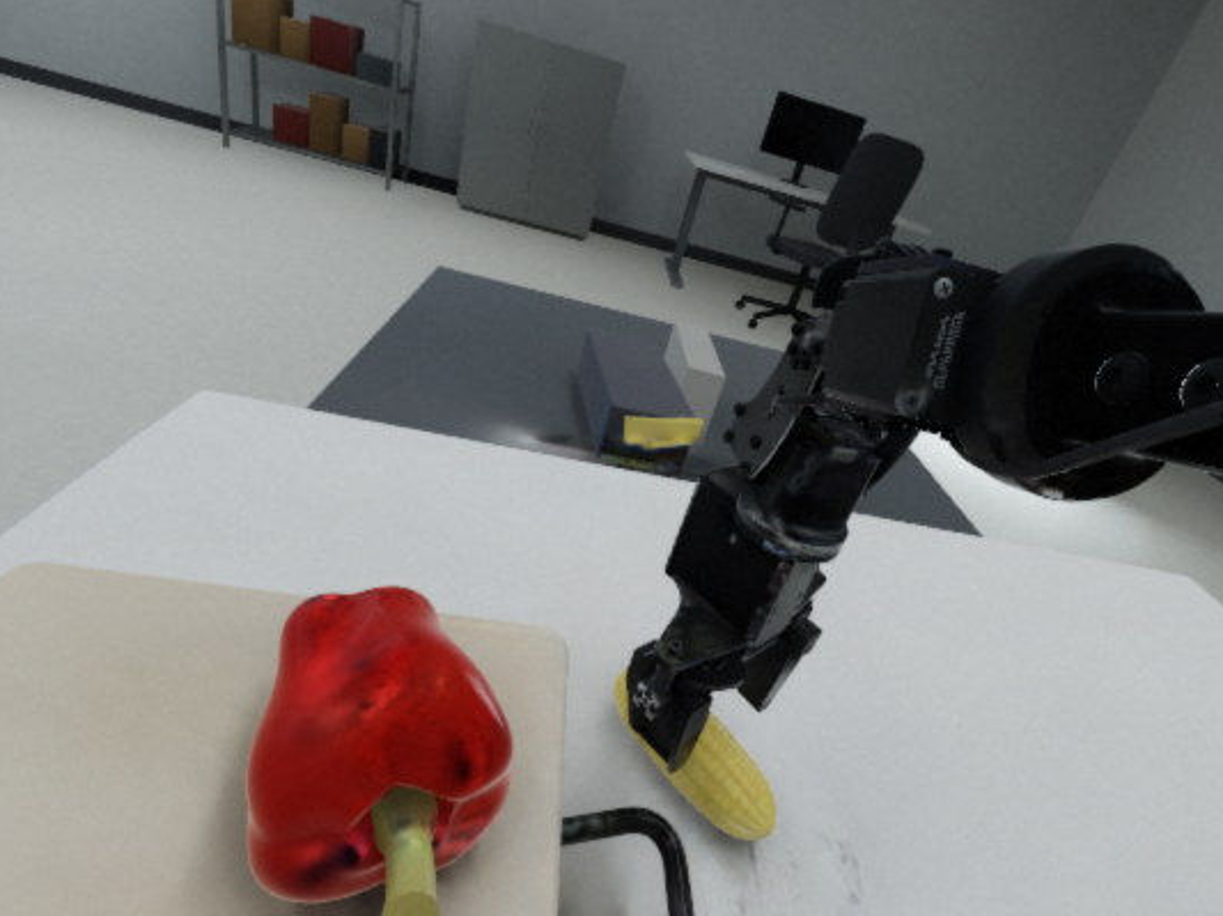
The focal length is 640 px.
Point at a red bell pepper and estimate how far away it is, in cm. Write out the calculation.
Location: (343, 722)
Edges: (257, 730), (511, 769)
Size in pixels = √((511 - 257)² + (769 - 730)²) = 257 px
Real size ≈ 4.8 cm
Depth = focal length × real size / size in pixels = 640 × 4.8 / 257 = 12.0 cm
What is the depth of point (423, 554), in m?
0.37
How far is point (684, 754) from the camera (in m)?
0.24
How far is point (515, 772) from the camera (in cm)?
16.3
